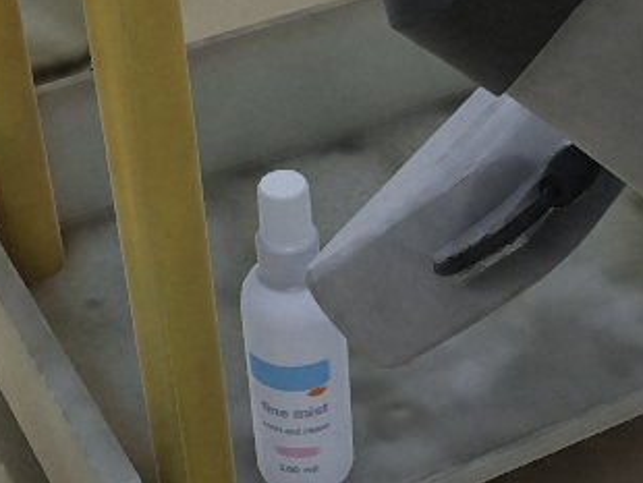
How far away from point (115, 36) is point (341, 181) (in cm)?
33.4

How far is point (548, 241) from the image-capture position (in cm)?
39.3

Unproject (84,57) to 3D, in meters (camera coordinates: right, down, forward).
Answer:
(-0.137, -0.107, 0.961)

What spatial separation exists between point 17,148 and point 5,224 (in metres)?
0.042

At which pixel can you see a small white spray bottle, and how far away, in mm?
[297,407], 597 mm

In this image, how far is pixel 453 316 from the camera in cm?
40.7

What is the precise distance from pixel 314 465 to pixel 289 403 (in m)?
0.033

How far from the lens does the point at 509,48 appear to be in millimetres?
271

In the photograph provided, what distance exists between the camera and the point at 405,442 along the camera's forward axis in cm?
64.7

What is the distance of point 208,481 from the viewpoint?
1.862 feet

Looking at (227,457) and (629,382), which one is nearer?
(227,457)

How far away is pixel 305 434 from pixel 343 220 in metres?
0.177

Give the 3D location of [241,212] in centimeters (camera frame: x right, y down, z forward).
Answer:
(-3.7, -1.4, 77.1)

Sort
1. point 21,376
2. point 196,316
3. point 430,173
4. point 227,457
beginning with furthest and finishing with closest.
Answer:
point 21,376, point 227,457, point 196,316, point 430,173

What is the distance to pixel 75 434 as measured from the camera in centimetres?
57.1

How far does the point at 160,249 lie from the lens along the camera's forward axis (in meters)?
0.505

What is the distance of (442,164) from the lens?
409mm

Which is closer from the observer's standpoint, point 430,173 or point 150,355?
point 430,173
